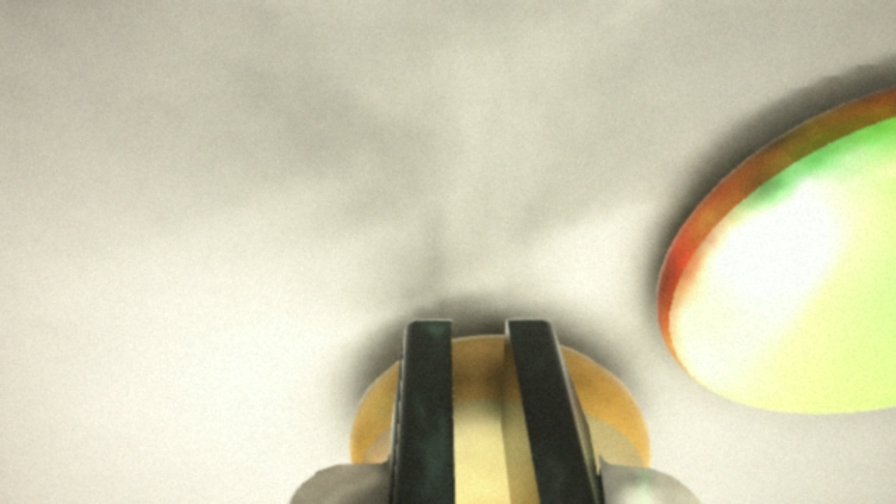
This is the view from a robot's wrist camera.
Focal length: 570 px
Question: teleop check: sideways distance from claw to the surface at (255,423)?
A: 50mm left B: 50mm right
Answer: A

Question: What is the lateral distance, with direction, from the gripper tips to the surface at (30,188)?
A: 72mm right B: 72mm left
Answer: B

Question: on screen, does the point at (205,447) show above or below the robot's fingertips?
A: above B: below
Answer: B

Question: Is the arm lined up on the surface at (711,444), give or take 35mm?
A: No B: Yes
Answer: A

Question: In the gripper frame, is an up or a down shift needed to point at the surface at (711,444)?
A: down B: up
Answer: A

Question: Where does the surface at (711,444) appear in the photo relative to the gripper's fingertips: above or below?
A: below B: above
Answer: A

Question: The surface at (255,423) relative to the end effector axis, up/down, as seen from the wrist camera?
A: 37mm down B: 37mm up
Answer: A

